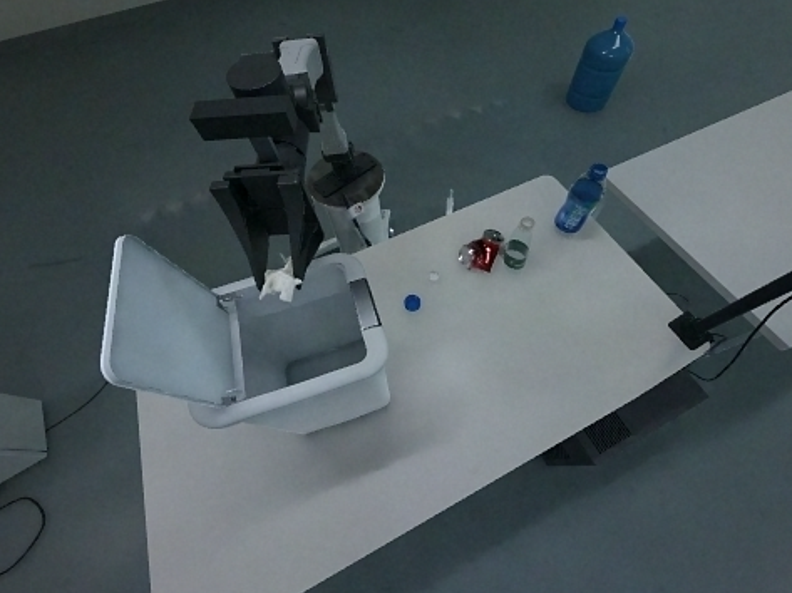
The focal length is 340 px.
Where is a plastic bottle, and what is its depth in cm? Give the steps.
Position in the image: (585, 188)
Edge pixels: (562, 236), (601, 164)
Apparent size = sqrt((601 - 562)^2 + (236 - 164)^2) = 82 px
Actual size ≈ 20.1 cm
Distance from the camera = focal length * actual size / apparent size = 340 * 20.1 / 82 = 83.3 cm
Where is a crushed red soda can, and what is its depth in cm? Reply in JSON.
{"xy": [473, 257], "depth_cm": 84.4}
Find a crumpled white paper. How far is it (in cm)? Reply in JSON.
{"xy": [288, 282], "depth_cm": 37.8}
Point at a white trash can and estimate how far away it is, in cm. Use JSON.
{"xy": [267, 362], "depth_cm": 68.2}
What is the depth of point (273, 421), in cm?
52.0
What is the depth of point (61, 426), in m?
1.461
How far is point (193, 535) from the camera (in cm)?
63.4
